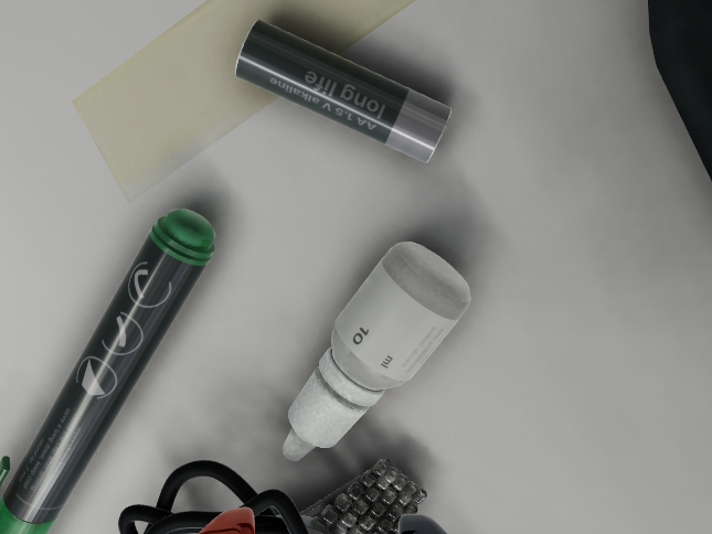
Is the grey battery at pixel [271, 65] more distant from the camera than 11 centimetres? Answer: Yes
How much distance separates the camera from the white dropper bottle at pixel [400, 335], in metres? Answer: About 0.178 metres
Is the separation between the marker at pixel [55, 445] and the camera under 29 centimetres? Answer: Yes
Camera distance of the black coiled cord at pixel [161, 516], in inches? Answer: About 7.9 inches
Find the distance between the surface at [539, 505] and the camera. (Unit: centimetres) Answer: About 21.5 centimetres
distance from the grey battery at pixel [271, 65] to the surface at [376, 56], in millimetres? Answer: About 26 millimetres
